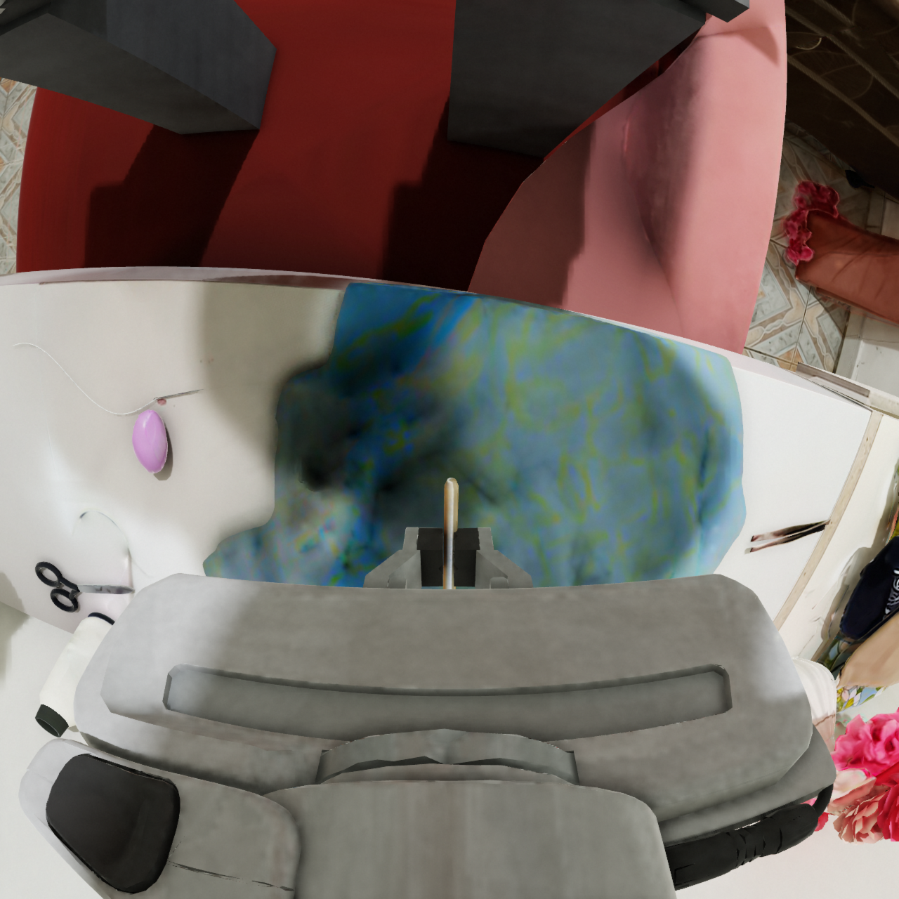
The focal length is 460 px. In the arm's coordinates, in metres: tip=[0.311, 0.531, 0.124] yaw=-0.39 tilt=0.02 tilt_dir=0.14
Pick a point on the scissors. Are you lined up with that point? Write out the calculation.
Scissors: pixel (102, 588)
Spot straight below the gripper: (446, 475)
Offset right in the picture ≈ -0.278 m
Offset up in the picture ≈ -0.112 m
Picture right, in the arm's axes = (cos(yaw), sin(yaw)) = (cos(-0.39), sin(-0.39)) = (0.925, -0.380)
Picture up, in the arm's axes = (-sin(yaw), cos(yaw)) = (0.380, 0.925)
Move = offset right × picture right + offset up × picture up = -0.278 × (0.925, -0.380) + (-0.112) × (0.380, 0.925) = (-0.300, 0.002) m
New position = tip + move = (0.311, 0.531) + (-0.300, 0.002) = (0.011, 0.533) m
Distance to move = √((-0.300)² + 0.002²) = 0.300 m
Lined up (within 0.02 m)? 0.300 ≥ 0.02, so no
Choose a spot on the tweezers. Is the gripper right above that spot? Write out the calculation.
Tweezers: pixel (794, 536)
Spot straight below the gripper: (446, 475)
Offset right in the picture ≈ 0.263 m
Offset up in the picture ≈ -0.063 m
Picture right, in the arm's axes = (cos(yaw), sin(yaw)) = (cos(-0.39), sin(-0.39)) = (0.925, -0.380)
Picture up, in the arm's axes = (-sin(yaw), cos(yaw)) = (0.380, 0.925)
Move = offset right × picture right + offset up × picture up = 0.263 × (0.925, -0.380) + (-0.063) × (0.380, 0.925) = (0.219, -0.158) m
New position = tip + move = (0.311, 0.531) + (0.219, -0.158) = (0.530, 0.373) m
Distance to move = √(0.219² + (-0.158)²) = 0.270 m
Lined up (within 0.02 m)? 0.270 ≥ 0.02, so no
